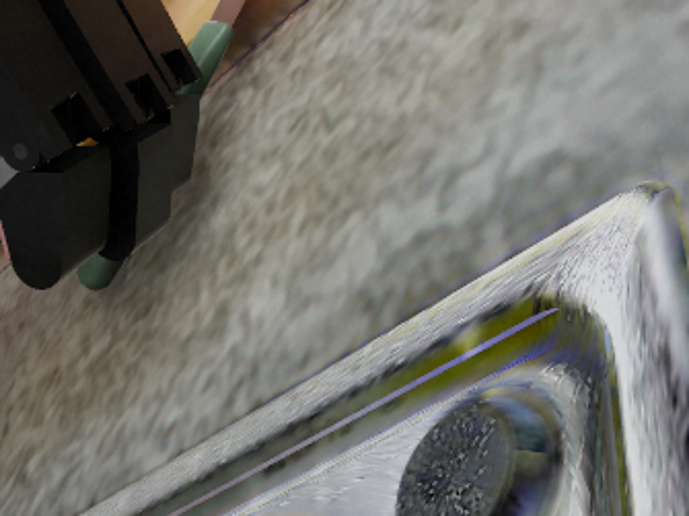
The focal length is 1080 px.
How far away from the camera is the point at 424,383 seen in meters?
0.206

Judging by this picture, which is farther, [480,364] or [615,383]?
[480,364]

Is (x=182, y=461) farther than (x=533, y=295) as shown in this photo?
Yes

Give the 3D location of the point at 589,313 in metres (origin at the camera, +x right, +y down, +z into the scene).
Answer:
(0.041, 0.009, 0.179)

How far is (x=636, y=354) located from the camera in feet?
0.528

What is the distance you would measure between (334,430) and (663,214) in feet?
0.270

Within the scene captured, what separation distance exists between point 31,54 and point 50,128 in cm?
2.1

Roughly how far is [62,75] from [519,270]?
0.142m

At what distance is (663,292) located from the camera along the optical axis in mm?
164

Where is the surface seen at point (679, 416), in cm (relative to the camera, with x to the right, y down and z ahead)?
(4.6, 2.2, 14.9)

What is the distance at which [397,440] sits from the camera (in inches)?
8.12

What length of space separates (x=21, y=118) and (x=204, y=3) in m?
0.163

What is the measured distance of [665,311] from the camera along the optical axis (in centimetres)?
16.2

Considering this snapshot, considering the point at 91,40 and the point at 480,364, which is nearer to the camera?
the point at 480,364

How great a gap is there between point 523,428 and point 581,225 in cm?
3.8

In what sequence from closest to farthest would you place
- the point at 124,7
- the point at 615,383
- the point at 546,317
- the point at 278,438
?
the point at 615,383 < the point at 546,317 < the point at 278,438 < the point at 124,7

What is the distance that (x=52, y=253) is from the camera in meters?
0.275

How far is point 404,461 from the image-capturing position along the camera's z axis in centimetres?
20.1

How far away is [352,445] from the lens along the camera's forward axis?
8.53 inches

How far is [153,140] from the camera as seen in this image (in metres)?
0.306

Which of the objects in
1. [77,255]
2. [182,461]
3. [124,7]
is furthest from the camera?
[124,7]

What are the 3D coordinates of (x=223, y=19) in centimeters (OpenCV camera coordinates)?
(-4.3, -8.4, 37.7)

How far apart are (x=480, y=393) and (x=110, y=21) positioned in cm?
16.8
